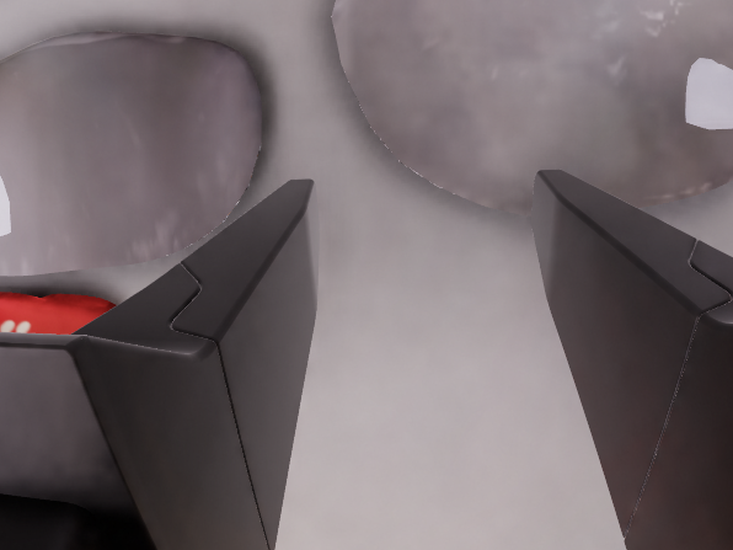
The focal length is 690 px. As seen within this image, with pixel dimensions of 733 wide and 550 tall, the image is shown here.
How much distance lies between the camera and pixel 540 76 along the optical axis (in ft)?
0.441

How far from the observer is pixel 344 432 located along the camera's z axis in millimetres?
168

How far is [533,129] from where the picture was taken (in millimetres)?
139

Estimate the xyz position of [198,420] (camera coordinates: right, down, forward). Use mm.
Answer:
(-14, 13, 57)

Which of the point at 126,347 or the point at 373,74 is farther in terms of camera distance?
the point at 373,74

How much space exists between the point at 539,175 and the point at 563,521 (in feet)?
0.379

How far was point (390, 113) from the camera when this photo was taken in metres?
0.138

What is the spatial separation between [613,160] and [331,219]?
62mm

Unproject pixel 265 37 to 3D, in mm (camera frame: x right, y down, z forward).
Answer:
(-21, -49, 137)

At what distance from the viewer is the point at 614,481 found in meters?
0.084

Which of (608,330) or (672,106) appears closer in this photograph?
(608,330)

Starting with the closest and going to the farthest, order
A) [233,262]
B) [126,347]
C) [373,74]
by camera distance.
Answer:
[126,347] < [233,262] < [373,74]

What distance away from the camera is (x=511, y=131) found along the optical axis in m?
0.140

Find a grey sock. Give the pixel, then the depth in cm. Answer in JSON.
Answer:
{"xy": [663, 14], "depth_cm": 12.9}

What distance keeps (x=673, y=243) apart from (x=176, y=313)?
0.182 ft

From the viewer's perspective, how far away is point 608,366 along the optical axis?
0.271 ft

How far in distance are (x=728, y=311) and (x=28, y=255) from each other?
0.143m

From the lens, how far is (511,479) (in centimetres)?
17.3
